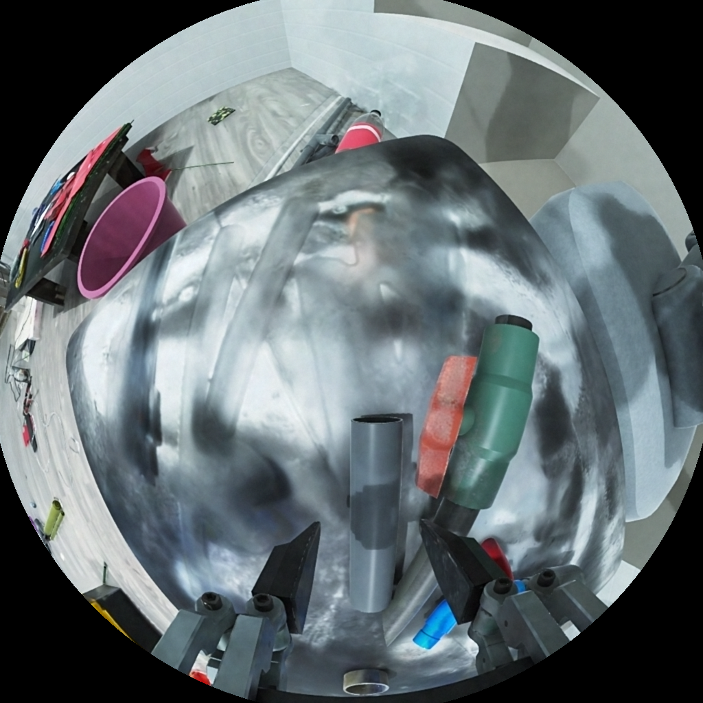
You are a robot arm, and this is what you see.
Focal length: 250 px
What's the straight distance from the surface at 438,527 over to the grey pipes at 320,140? It comes to 0.695 m.
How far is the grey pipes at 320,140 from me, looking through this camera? The depth is 0.447 m.
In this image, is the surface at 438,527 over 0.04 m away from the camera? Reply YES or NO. YES.
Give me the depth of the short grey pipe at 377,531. That's 0.100 m.
